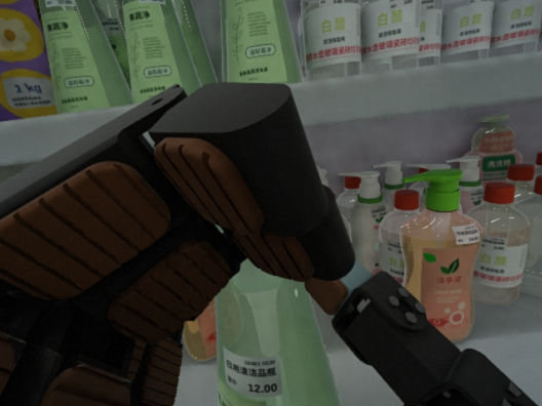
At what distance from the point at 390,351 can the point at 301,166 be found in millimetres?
94

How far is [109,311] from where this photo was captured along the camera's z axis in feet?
0.181

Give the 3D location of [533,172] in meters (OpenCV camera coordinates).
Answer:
(0.393, -0.046, 0.399)

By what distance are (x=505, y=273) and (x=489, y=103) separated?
11.66 inches

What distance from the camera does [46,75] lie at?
0.335 m

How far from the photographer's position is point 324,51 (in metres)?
0.309

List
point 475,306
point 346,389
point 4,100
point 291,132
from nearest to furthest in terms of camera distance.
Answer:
point 291,132 → point 346,389 → point 4,100 → point 475,306

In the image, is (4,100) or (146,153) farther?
(4,100)

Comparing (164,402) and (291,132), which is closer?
(291,132)

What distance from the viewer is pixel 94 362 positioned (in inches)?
2.31

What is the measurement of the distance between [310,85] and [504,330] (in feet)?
1.277

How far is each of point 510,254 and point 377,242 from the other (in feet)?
0.520

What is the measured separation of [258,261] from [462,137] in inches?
23.07

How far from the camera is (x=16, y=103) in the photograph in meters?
0.321

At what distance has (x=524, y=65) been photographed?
0.150 metres

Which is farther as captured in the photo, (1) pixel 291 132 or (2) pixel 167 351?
(2) pixel 167 351

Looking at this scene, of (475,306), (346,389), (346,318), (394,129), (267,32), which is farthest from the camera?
(394,129)

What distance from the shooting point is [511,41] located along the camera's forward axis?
0.385 m

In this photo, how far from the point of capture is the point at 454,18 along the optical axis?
381 mm

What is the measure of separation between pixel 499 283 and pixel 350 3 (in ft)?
1.297

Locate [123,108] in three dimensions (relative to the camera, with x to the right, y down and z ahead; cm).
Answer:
(-8.9, -5.7, 15.8)

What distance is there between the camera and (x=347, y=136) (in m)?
0.499

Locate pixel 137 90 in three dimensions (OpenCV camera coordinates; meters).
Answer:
(-0.151, -0.128, 0.297)
